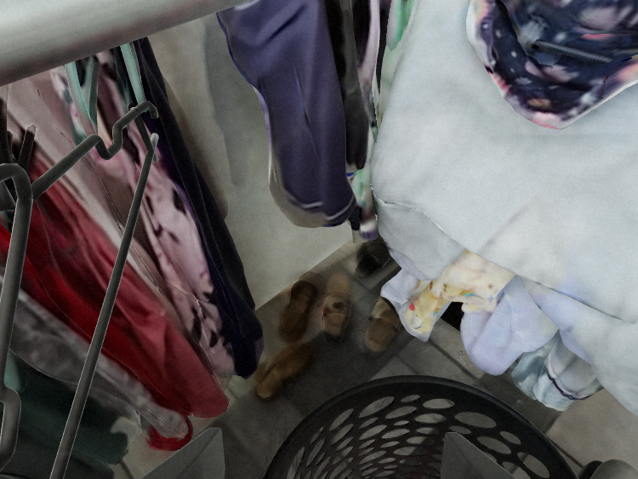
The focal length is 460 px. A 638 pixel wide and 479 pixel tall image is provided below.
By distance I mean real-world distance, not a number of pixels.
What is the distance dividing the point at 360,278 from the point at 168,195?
1004 millimetres

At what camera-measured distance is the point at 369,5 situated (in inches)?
17.02

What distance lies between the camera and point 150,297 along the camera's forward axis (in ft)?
1.801

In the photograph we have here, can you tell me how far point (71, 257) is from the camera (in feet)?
1.559

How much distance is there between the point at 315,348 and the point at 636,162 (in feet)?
3.325

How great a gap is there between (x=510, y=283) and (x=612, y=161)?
0.226m

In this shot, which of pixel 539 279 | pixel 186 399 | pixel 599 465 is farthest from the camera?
pixel 599 465

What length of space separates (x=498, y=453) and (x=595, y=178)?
0.478 metres

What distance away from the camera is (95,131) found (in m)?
0.326

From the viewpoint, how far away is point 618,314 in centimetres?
39.6

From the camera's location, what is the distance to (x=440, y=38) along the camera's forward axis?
37.4 cm

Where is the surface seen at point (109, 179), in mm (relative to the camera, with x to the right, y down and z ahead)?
(-210, -59, 464)

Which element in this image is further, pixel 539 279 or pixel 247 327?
pixel 247 327

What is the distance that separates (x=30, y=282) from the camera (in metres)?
0.435

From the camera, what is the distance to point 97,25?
5.13 inches

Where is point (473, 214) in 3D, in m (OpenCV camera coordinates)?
(0.151, -0.023, 0.447)

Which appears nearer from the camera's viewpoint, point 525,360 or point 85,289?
point 85,289
